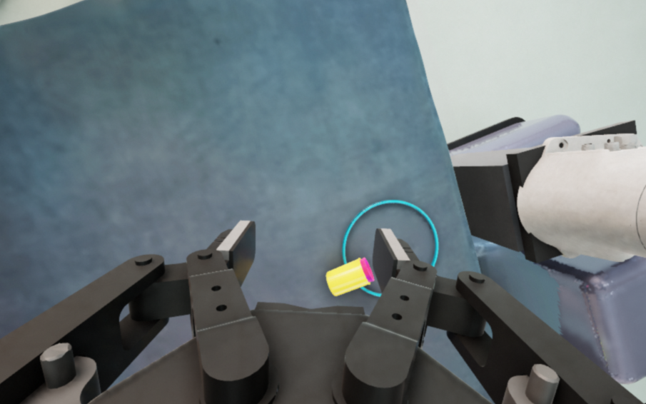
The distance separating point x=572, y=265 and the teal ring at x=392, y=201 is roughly 362 mm.
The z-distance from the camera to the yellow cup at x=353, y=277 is 385 mm.
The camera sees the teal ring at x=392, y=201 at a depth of 418 mm.
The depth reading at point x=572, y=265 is 506 mm.
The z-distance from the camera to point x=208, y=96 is 378 mm.
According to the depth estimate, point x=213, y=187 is 391 mm from the camera.
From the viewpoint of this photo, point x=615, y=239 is 327 mm away.
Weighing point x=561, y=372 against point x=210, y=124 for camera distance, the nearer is point x=561, y=372.
